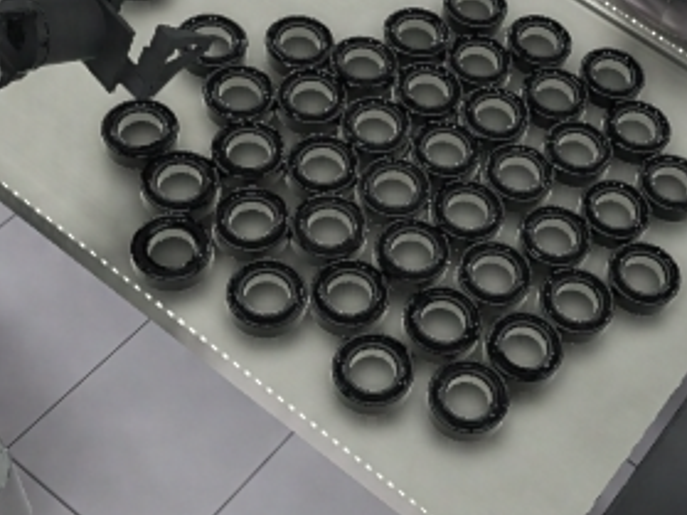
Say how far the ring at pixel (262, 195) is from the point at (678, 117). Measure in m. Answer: Roughly 0.463 meters.
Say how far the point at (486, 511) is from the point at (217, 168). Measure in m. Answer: Roughly 0.414 meters.
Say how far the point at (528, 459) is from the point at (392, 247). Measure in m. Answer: Roughly 0.241 meters.
